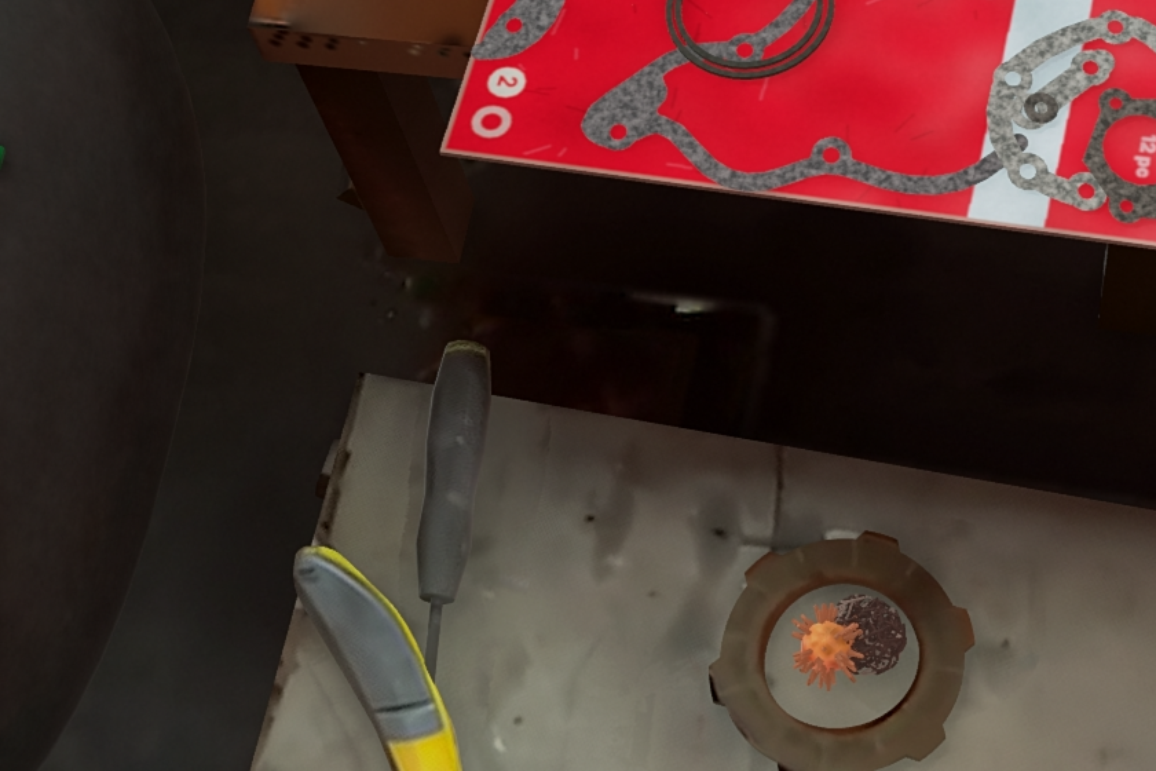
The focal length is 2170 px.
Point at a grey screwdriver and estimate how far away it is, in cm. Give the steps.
Position in the image: (457, 467)
Endpoints: (427, 670), (468, 341)
Apparent size = sqrt((468 - 427)^2 + (670 - 341)^2) = 332 px
Physical size: about 13.3 cm
Depth = focal length * physical size / apparent size = 2170 * 13.3 / 332 = 86.9 cm
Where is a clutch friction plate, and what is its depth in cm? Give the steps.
Position in the image: (780, 584)
Endpoints: (728, 619), (959, 692)
Apparent size = sqrt((959 - 728)^2 + (692 - 619)^2) = 242 px
Physical size: about 9.2 cm
Depth = focal length * physical size / apparent size = 2170 * 9.2 / 242 = 82.5 cm
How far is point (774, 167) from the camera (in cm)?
81.3
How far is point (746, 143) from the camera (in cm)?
81.9
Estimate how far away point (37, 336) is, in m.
0.817
